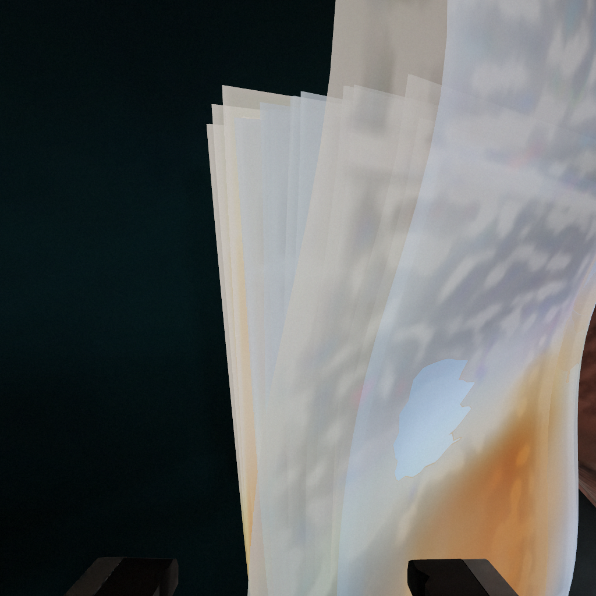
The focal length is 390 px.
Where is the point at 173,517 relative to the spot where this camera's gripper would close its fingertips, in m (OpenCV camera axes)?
(-0.032, 0.000, 0.026)

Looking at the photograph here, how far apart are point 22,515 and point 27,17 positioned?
104mm

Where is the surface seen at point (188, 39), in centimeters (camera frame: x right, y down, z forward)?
(-2.7, -6.5, 9.8)

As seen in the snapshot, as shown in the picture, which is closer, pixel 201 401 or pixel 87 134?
pixel 87 134

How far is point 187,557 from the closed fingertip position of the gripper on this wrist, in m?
0.044

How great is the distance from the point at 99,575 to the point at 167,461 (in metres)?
0.034

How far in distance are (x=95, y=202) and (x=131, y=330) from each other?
30mm

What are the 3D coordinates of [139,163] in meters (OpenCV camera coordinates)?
(-0.038, -0.032, 0.093)

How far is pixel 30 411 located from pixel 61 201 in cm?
4.6

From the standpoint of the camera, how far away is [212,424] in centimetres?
10.9

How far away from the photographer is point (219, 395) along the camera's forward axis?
0.109m

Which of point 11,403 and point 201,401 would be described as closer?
point 11,403

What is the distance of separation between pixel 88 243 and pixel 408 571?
3.77 inches

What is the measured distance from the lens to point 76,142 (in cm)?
8.5

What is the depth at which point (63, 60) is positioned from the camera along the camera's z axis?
8.2 cm

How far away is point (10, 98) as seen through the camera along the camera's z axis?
7.8cm

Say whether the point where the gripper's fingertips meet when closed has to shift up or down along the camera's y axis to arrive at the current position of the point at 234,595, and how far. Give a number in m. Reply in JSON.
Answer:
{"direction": "down", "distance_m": 0.031}

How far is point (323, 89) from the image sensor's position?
12.4 cm

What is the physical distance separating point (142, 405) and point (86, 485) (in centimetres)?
2.1

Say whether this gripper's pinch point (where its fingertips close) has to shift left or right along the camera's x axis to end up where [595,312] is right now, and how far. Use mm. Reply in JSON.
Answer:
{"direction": "right", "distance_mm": 170}

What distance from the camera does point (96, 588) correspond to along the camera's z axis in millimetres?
64

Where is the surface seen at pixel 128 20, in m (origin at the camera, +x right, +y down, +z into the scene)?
(-0.039, -0.064, 0.089)

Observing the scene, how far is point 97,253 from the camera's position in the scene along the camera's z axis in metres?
0.089

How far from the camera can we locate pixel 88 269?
0.288ft
